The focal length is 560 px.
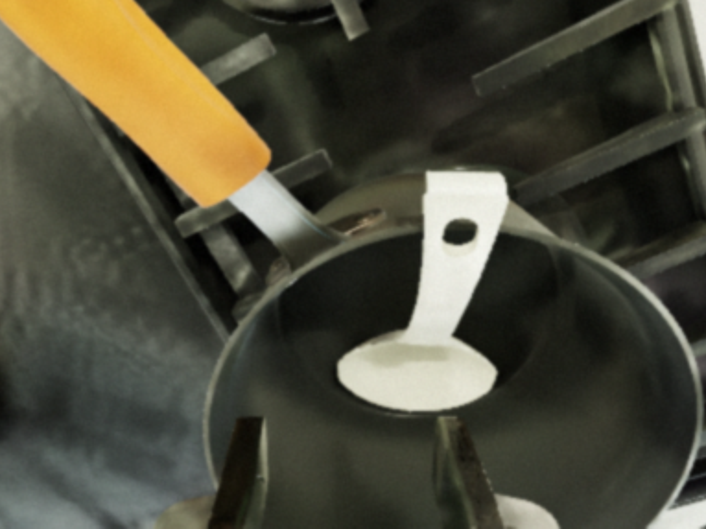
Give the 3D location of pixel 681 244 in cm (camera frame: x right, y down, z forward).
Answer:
(16.4, -1.0, 29.1)

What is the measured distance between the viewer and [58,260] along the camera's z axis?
29.8cm

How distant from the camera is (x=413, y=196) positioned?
22.0cm

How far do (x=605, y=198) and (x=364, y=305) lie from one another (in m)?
0.156

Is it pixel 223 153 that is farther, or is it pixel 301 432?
pixel 301 432

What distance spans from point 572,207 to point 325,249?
0.680ft

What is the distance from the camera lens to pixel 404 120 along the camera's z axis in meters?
0.316

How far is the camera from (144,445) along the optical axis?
348mm

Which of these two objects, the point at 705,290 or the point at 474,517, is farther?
the point at 705,290

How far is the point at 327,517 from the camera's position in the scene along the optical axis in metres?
0.252

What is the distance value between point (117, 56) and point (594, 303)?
0.209 metres

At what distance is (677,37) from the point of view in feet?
0.864

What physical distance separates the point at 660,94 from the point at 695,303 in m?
0.130

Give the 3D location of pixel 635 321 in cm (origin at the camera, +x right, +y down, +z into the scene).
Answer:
(10.0, 2.0, 20.5)

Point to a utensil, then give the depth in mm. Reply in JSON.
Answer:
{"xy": [393, 358], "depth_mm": 309}

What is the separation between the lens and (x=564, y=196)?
333 millimetres

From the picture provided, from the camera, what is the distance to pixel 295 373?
0.304m

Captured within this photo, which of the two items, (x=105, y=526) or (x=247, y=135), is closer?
(x=247, y=135)
